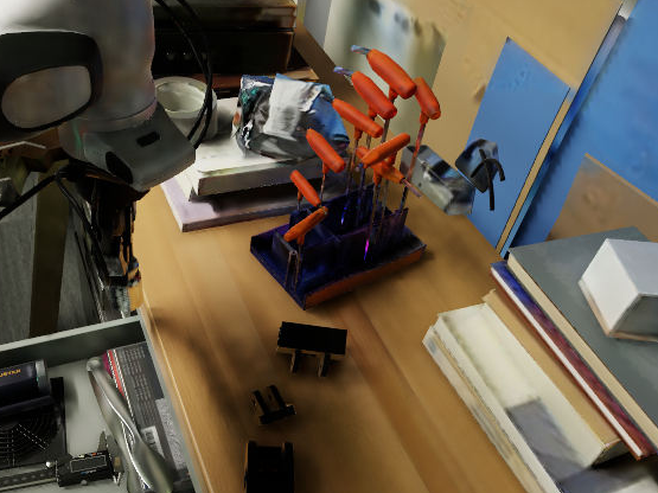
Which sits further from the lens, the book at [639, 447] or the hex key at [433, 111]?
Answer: The hex key.
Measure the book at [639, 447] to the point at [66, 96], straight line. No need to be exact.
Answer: 56cm.
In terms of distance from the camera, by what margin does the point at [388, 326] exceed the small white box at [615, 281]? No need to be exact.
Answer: 20cm.
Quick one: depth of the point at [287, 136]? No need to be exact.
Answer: 92cm.
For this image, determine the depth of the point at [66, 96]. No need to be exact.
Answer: 49cm.
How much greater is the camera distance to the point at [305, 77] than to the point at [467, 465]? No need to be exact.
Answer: 39cm.
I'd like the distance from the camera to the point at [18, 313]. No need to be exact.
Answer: 190cm.
